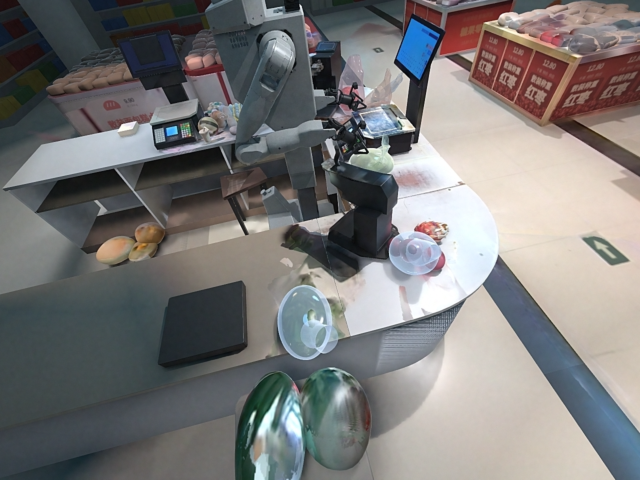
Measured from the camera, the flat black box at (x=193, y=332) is one hundred six centimetres away.
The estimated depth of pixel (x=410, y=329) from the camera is one hundred nineteen centimetres.
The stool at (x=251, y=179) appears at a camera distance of two hundred twenty-two centimetres.
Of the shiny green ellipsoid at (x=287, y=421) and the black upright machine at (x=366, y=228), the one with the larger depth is the black upright machine.
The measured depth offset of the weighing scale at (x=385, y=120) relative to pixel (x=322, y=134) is forty centimetres.
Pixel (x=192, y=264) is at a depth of one hundred thirty-three centimetres.
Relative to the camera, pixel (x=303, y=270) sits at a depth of one hundred twenty-four centimetres.
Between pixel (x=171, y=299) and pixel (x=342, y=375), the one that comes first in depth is pixel (x=342, y=375).
